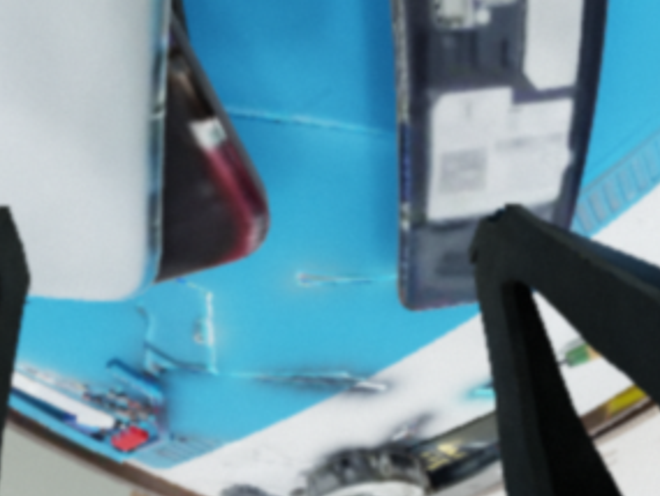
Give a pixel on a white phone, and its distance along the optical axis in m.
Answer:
(17, 47), 0.083 m

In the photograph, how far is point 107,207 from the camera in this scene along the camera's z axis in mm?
110

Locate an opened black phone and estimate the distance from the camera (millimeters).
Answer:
(471, 3), 111 millimeters

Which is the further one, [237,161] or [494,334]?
[237,161]

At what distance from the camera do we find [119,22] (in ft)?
0.27

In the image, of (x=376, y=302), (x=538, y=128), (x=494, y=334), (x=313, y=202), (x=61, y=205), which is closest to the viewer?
(x=494, y=334)

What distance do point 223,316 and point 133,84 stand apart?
0.398 ft

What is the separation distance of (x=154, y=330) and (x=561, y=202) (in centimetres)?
15.7

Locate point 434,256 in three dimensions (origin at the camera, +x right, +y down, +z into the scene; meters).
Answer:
(0.033, 0.003, 0.163)

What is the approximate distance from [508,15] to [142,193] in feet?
0.32

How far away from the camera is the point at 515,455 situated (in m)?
0.07

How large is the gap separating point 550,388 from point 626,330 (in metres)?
0.03

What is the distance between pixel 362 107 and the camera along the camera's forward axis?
0.488 feet

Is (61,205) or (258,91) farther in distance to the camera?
(258,91)

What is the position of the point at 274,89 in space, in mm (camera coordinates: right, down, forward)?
(-15, -44, 141)

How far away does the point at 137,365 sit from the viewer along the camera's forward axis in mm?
215

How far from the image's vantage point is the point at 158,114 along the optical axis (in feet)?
0.33

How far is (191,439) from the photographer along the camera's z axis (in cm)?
26.0

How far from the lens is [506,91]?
5.06 inches
